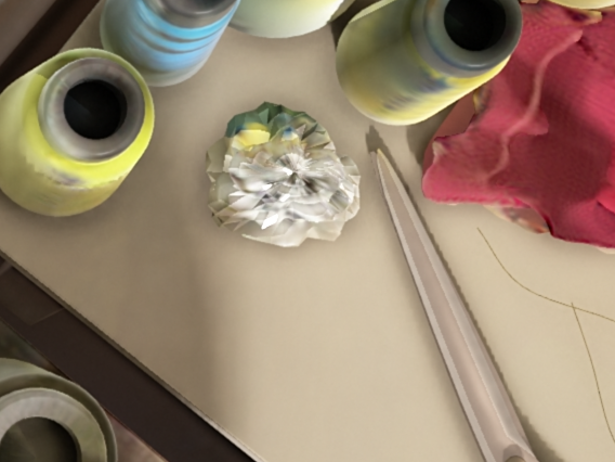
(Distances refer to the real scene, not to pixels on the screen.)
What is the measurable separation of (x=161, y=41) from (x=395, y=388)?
0.18m

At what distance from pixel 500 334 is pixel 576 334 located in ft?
0.10

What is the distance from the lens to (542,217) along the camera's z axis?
1.14 metres

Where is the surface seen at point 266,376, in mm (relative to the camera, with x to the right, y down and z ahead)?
(-15, 55, 1136)

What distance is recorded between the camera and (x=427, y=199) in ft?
3.78

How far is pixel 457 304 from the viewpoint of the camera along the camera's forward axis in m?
1.14

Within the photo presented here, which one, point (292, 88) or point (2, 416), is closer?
point (2, 416)

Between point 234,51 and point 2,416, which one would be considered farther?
point 234,51

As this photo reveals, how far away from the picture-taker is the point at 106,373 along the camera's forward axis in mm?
1952

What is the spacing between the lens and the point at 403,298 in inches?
45.15

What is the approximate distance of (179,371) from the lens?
1.13 m

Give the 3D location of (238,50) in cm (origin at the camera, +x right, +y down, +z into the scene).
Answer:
(-2.6, -6.9, 114.3)

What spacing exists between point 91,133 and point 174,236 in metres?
0.12

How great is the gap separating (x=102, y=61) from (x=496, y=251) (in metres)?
0.21

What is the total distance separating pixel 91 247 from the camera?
1128mm

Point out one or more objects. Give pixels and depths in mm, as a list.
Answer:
- crumpled silvery ball [254, 167]: 1112 mm
- black handled scissors [511, 451]: 1141 mm
- small yellow cylinder [424, 68]: 1032 mm
- blue cylinder [187, 20]: 1002 mm

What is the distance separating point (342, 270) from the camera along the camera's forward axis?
3.752 ft
